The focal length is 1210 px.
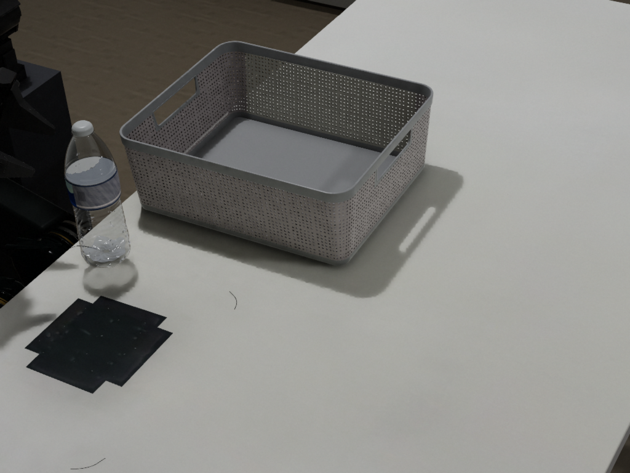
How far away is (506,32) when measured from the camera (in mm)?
2036

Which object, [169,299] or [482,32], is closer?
[169,299]

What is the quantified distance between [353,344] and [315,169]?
37.2 cm

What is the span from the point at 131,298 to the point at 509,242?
19.48 inches

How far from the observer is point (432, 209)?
5.421 feet

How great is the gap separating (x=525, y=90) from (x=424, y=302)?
53.1 cm

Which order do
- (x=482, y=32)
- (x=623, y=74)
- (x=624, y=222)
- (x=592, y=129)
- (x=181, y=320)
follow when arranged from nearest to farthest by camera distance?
(x=181, y=320), (x=624, y=222), (x=592, y=129), (x=623, y=74), (x=482, y=32)

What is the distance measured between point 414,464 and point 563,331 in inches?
10.86

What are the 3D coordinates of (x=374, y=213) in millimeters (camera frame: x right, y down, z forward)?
(78, -30, 1592)

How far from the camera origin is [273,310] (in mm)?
1501

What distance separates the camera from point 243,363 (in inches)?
56.24

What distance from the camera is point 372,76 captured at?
1.707 meters

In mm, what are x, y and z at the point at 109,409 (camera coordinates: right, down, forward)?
(-234, 197, 1379)

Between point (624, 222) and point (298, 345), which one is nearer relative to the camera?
point (298, 345)

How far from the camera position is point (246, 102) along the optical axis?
184.5 cm

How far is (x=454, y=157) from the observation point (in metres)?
1.749

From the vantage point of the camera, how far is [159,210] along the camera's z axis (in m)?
1.667
